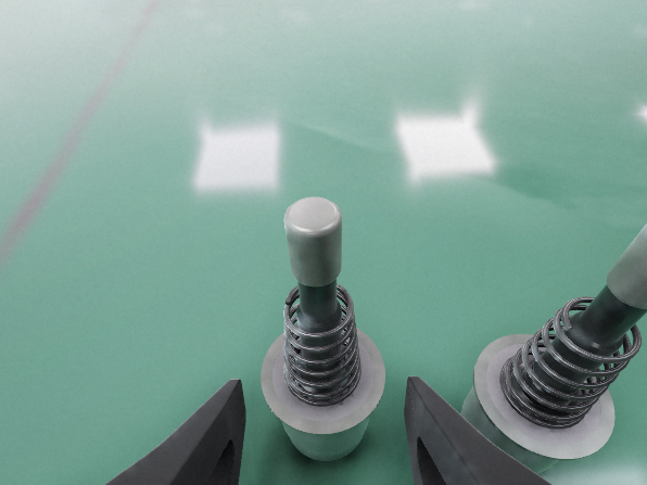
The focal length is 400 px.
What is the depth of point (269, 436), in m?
0.121
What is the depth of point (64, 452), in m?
0.119
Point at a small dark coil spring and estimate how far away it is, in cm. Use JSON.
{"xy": [596, 386], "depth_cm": 7.5}
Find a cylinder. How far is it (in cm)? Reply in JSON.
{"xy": [320, 437], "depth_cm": 9.7}
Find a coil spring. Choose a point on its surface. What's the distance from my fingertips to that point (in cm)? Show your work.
Where the fingertips would meet: at (324, 396), depth ≈ 10.7 cm
Coil spring: at (356, 367), depth ≈ 9.2 cm
Ahead = object depth - fingertip depth = 9.2 - 10.7 = -1.5 cm
Right of the fingertips ≈ 0.7 cm
Down from the fingertips ≈ -1.1 cm
Straight-line distance = √(ahead² + right² + down²) = √((-1.5)² + 0.7² + (-1.1)²) = 2.0 cm
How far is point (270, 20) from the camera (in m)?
0.357
